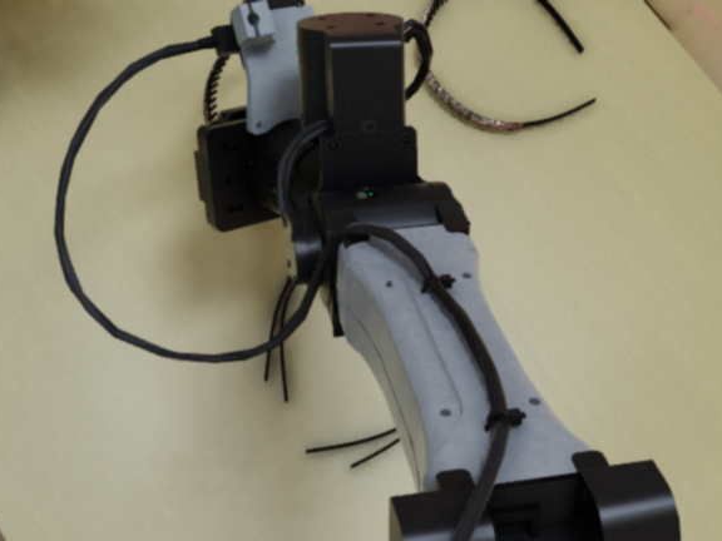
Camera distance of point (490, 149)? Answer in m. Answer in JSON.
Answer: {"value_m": 0.889}
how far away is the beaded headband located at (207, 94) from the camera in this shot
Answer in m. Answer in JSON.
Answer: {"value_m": 0.785}
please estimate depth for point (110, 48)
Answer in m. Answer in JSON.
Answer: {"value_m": 0.872}
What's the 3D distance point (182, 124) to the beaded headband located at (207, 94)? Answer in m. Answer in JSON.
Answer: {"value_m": 0.083}
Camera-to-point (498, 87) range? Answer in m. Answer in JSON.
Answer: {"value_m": 0.905}
